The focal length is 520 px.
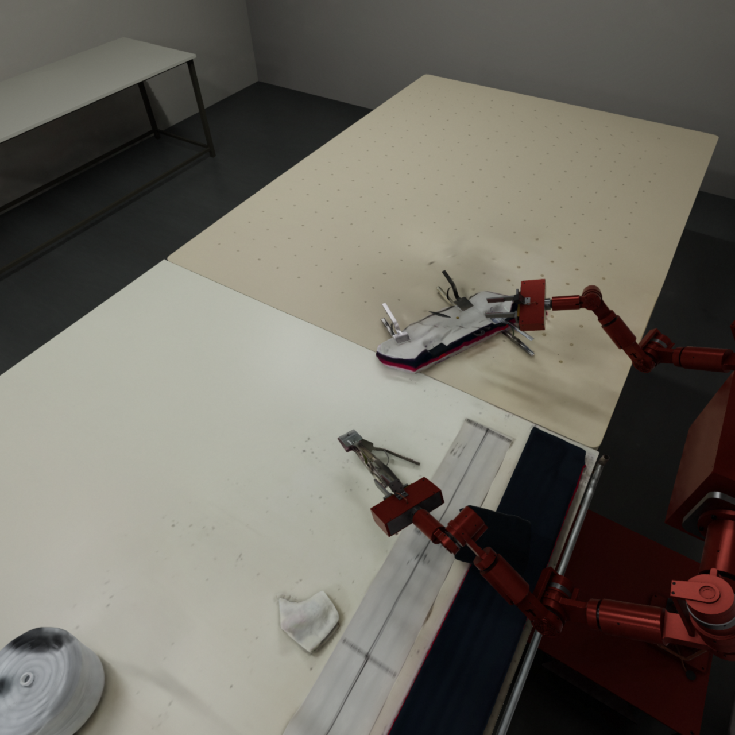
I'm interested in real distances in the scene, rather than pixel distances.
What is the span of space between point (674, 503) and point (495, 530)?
0.395 m

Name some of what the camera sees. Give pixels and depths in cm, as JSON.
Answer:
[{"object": "metal clamp", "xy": [355, 441], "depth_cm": 144.8}]

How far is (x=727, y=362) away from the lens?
1.420m

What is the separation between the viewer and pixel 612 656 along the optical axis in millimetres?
1662

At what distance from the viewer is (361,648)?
1.211 metres

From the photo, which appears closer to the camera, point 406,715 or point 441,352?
point 406,715

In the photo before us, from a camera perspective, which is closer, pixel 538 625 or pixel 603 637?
pixel 538 625

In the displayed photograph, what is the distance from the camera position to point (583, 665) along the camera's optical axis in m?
1.648

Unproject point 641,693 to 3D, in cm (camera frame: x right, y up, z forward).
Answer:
(84.1, -100.0, 159.5)

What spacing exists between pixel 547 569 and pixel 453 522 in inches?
10.46

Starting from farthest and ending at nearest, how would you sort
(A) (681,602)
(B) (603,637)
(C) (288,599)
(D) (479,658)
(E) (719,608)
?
(B) (603,637) > (C) (288,599) > (D) (479,658) > (A) (681,602) > (E) (719,608)

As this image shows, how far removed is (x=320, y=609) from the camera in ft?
4.052

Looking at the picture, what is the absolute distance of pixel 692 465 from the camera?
3.764 feet

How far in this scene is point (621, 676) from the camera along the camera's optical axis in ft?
5.332

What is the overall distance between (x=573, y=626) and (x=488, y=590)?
0.675 m

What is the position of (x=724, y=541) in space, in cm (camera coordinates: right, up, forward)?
(66.1, -32.2, 96.1)

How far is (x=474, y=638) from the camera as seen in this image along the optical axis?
1197mm

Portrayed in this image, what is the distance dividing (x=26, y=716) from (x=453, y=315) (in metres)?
1.549
